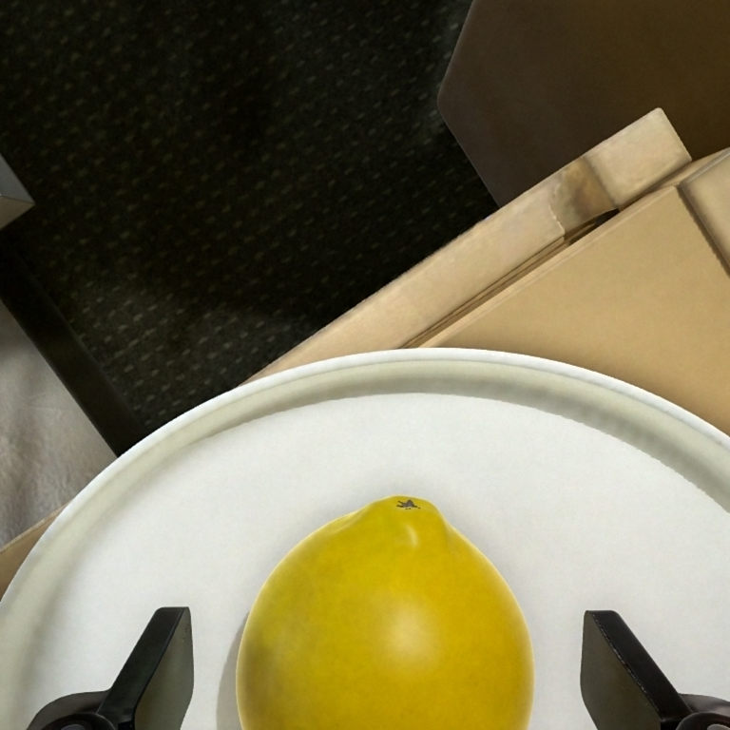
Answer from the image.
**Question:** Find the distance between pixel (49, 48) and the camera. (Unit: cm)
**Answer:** Around 86.4 cm

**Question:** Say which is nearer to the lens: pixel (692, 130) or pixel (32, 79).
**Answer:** Pixel (692, 130)

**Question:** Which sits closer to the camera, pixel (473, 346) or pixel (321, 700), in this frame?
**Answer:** Pixel (321, 700)

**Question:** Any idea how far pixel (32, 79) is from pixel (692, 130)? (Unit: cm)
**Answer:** Around 84.7 cm

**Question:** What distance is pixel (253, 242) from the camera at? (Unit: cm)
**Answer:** Around 89.1 cm

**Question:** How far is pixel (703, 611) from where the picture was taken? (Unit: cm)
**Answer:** Around 18.6 cm

